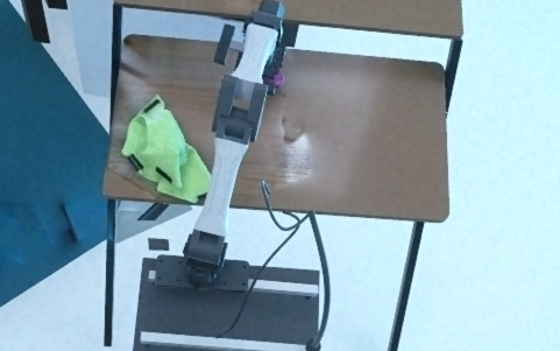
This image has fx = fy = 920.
> Say the depth of the green cloth @ <168, 152>. Answer in m. No need to be exact. Leave out the unit.
2.1
> What distance is the spot at <236, 125> from the camera at in m? No need to be exact. Leave out the unit.
1.8
> From this vantage point, how far off is the spot at <263, 114> in m? No need to be exact. Leave out the unit.
2.2
> Which one is closer up, the spot at <246, 62> or the spot at <87, 9>?
spot at <246, 62>
> How far from the camera would you say the spot at <219, 288> is in m? No need to be exact. Leave out the unit.
2.0
> I want to know how far the green cloth @ <168, 152> is from the spot at <246, 62>. Answer in m. No need to be exact. Leave out the unit.
0.3
> Give the depth of the spot at <402, 211> relative to the camera. Answer in m. No need to be exact. Leave out the unit.
2.1
